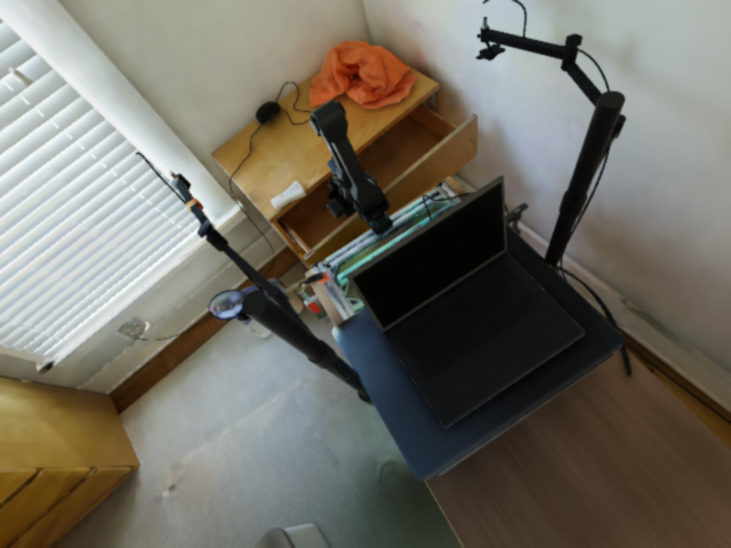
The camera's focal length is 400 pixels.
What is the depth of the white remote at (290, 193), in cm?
137.1
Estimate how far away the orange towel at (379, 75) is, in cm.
157.9
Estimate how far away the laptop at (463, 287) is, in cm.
82.0
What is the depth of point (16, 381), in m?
1.672
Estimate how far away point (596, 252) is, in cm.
150.5
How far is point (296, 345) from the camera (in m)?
0.615
